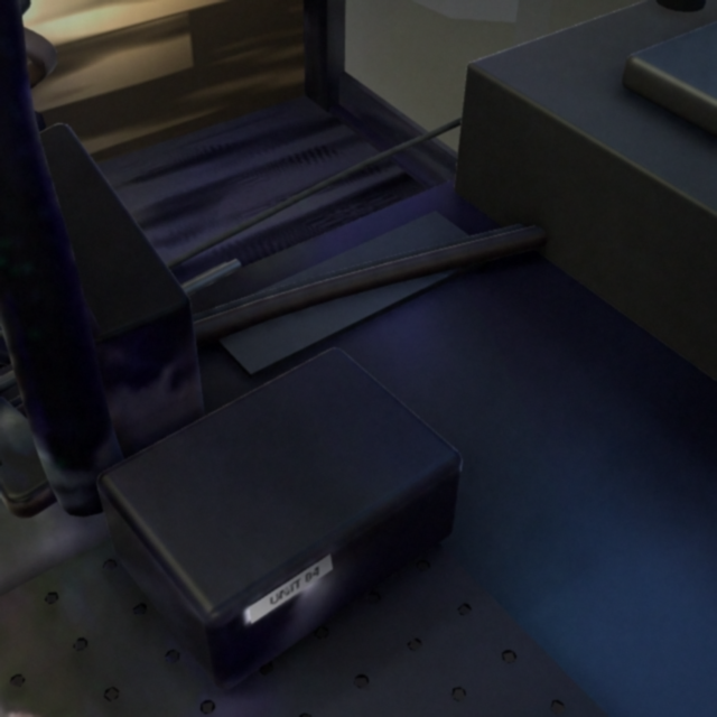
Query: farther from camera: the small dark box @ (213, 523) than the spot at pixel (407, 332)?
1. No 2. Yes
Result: 1. No
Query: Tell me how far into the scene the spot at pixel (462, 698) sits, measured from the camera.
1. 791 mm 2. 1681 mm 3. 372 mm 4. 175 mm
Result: 3. 372 mm
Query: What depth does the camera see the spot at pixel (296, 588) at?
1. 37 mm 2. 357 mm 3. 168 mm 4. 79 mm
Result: 2. 357 mm
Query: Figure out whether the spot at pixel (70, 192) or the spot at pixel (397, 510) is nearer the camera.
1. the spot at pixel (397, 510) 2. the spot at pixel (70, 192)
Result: 1. the spot at pixel (397, 510)
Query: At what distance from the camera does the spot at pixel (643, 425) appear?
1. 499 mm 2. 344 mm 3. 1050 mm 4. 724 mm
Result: 1. 499 mm
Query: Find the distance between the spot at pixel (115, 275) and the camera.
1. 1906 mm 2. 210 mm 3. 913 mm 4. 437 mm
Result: 4. 437 mm
